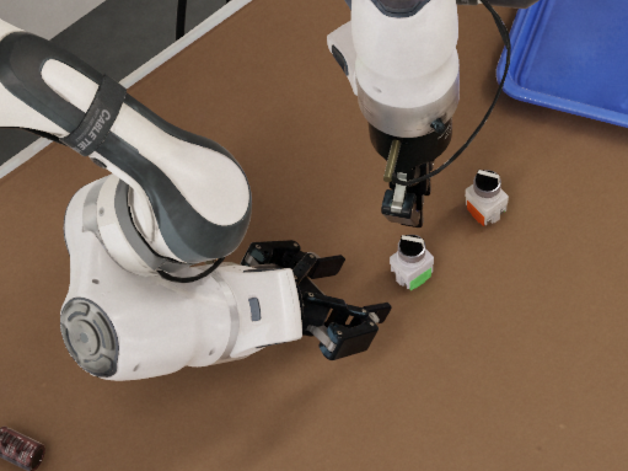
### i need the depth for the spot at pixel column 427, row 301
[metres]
1.99 m.

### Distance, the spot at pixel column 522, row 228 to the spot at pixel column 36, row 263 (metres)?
0.50 m.

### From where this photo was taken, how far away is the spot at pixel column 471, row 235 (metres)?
2.03 m.

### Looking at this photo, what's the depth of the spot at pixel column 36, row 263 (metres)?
2.03 m.

